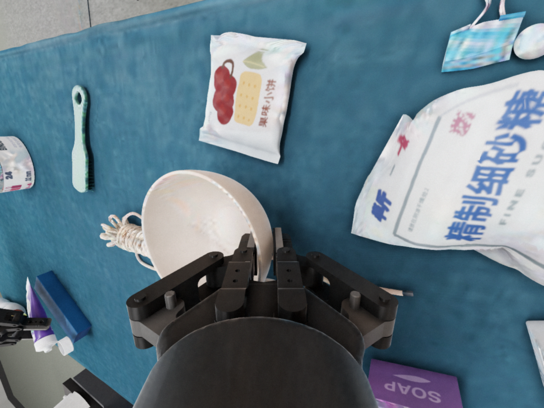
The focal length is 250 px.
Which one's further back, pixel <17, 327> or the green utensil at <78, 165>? Pixel <17, 327>
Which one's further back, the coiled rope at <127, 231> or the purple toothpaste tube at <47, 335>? The purple toothpaste tube
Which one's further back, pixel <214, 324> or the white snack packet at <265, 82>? The white snack packet at <265, 82>
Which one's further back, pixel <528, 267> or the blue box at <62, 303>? The blue box at <62, 303>
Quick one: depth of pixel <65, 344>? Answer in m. About 0.505 m
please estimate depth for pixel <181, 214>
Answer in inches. About 9.4 in
